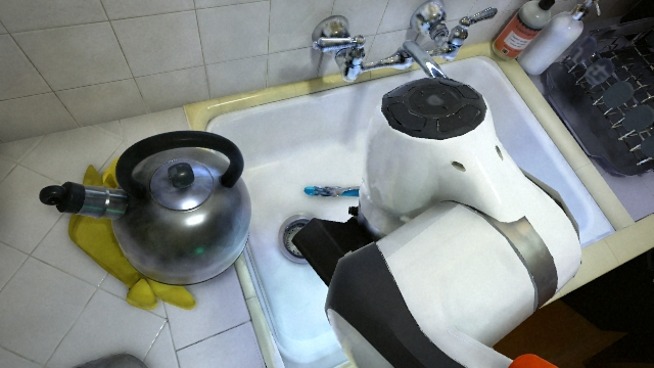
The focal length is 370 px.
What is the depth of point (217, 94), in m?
0.68
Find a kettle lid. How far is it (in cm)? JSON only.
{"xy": [188, 177], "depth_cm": 44.1}
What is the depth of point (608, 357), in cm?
149.2
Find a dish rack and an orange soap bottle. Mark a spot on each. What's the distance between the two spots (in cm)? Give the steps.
Dish rack: pixel (603, 128), depth: about 83.6 cm
Orange soap bottle: pixel (509, 39), depth: about 84.0 cm
Difference in the image plane: about 29.4 cm
Depth difference = 84.0 - 83.6 = 0.4 cm
Distance = sqrt(difference in the image plane^2 + depth difference^2) = sqrt(29.4^2 + 0.4^2) = 29.4 cm
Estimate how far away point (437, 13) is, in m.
0.68
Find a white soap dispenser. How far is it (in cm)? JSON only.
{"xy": [532, 53], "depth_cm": 85.1}
